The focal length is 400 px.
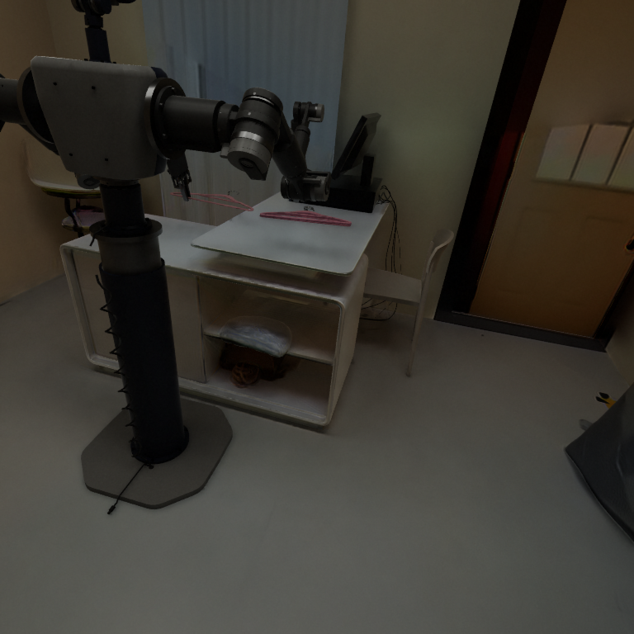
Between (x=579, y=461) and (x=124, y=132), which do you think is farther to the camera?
(x=579, y=461)

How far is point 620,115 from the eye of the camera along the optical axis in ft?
6.63

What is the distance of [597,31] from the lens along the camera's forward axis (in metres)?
1.90

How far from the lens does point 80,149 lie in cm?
93.6

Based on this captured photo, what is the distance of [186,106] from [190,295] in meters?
0.81

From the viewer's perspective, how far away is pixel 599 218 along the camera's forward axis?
2261mm

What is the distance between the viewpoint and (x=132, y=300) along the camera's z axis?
1136 mm

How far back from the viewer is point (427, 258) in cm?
207.8

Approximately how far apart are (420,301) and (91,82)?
1.49 m

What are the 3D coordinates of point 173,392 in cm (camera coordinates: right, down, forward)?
(-50.1, 26.4, 138.4)

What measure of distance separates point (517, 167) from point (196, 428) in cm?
217.6

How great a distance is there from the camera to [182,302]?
62.52 inches

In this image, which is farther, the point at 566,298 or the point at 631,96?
the point at 566,298

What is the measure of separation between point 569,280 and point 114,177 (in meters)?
2.55

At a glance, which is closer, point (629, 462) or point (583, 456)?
point (629, 462)

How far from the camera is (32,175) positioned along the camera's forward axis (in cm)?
223.3

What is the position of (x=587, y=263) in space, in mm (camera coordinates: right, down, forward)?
(1633, -322, 2390)
